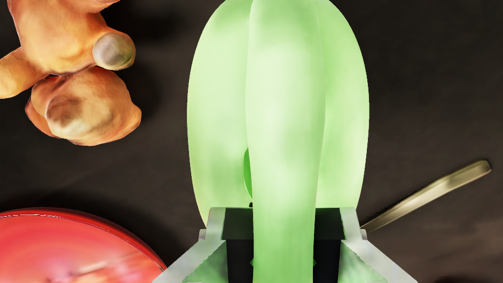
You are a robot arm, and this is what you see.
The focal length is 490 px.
Distance from the claw tips to the orange brown plush toy located at column 66, row 14 is estimated at 0.174 meters.
Distance from the claw tips to the gold fork is estimated at 0.223 meters.
